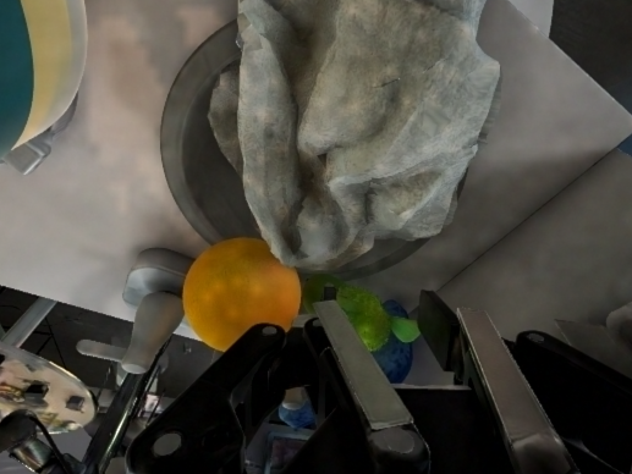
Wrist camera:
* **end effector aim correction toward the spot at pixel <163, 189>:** left by 4.7 inches and up by 2.3 inches
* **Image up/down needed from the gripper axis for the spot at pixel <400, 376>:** down
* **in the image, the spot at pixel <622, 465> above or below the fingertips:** below
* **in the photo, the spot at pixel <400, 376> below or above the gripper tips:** below
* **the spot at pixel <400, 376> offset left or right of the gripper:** right by 0.8 inches
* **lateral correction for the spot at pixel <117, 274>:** left
